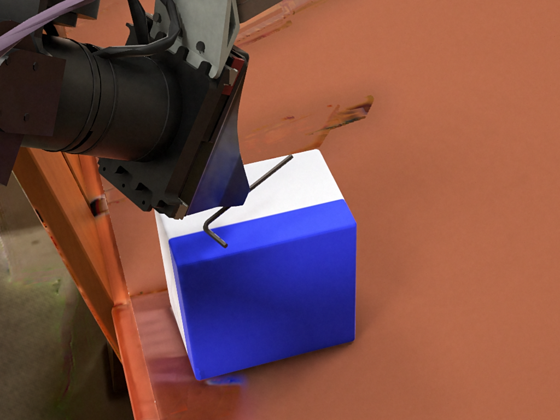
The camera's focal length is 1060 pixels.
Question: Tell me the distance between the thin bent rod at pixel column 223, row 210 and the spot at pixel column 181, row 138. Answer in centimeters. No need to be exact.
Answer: about 11cm

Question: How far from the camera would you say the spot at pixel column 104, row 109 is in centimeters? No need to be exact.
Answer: about 52cm

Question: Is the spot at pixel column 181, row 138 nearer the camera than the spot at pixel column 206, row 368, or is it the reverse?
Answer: the spot at pixel column 181, row 138

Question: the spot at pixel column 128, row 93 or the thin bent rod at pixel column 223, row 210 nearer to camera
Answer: the spot at pixel column 128, row 93

